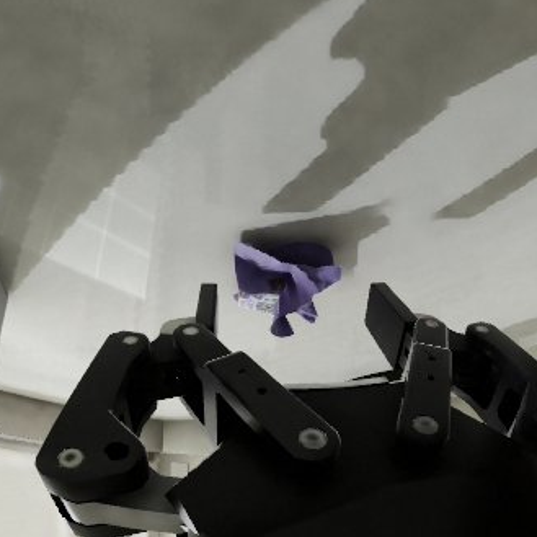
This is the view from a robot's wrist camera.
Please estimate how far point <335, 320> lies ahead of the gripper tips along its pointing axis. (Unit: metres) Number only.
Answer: 0.078
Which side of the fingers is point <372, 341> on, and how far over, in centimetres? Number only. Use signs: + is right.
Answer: 9.7
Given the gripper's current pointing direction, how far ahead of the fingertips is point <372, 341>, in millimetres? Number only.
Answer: 120
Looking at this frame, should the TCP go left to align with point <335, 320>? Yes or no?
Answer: no
